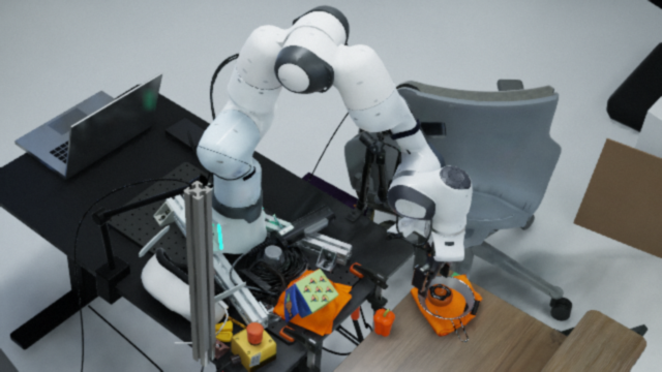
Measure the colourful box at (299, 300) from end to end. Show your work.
Actual size ≈ 12.6 cm
Edge pixels: (284, 311), (329, 281)
Size in pixels = √((329 − 284)² + (311 − 281)²) = 54 px
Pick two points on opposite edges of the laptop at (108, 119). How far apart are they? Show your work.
Actual size ≈ 36.9 cm
Edge pixels: (38, 161), (159, 91)
Size in pixels = √((159 − 38)² + (161 − 91)²) = 140 px
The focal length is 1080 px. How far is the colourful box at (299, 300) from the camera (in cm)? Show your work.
Distance from the camera = focal length × actual size ÷ size in pixels = 1080 × 12.6 ÷ 54 = 252.0 cm
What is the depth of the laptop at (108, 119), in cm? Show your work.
Distance from the camera = focal length × actual size ÷ size in pixels = 1080 × 36.9 ÷ 140 = 284.7 cm
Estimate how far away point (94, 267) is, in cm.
262.4
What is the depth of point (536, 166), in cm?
301.0
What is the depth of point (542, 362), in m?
2.50
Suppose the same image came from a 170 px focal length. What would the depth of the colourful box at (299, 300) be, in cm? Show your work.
Distance from the camera = focal length × actual size ÷ size in pixels = 170 × 12.6 ÷ 54 = 39.7 cm
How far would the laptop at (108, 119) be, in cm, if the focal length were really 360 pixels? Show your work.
Distance from the camera = focal length × actual size ÷ size in pixels = 360 × 36.9 ÷ 140 = 94.9 cm
